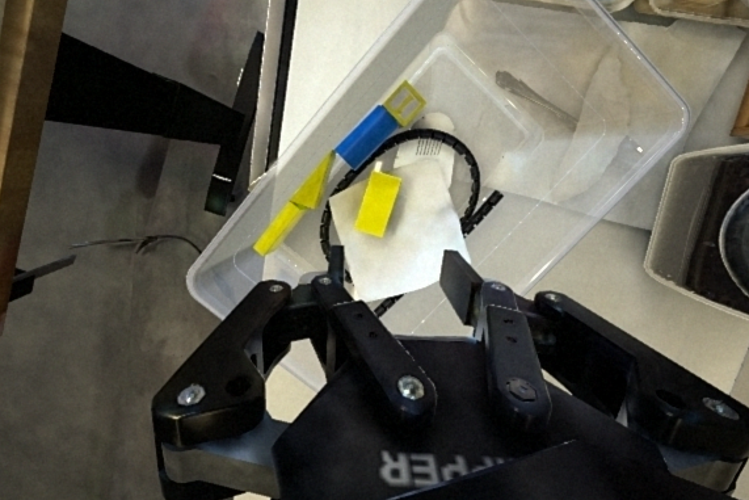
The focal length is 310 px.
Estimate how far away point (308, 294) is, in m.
0.119
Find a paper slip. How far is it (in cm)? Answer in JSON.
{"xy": [409, 154], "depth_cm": 31.4}
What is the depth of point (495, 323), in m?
0.092
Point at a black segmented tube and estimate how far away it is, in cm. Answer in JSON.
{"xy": [450, 139], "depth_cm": 30.0}
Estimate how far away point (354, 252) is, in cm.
32.8
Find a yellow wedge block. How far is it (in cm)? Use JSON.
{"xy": [318, 177], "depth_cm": 28.9}
